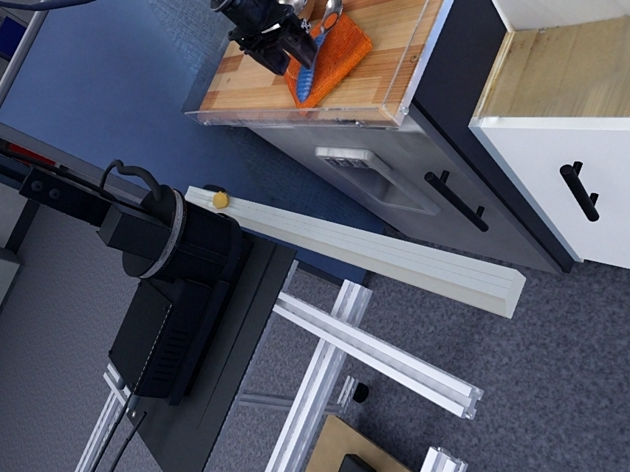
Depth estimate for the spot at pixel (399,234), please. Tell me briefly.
Depth: 108.3 centimeters.
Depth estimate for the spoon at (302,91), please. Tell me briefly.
Depth: 47.1 centimeters.
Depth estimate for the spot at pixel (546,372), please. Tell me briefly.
Depth: 78.0 centimeters.
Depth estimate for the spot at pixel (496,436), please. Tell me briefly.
Depth: 79.3 centimeters.
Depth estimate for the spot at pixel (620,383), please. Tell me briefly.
Depth: 71.0 centimeters.
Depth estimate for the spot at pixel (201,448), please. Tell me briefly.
Depth: 40.1 centimeters.
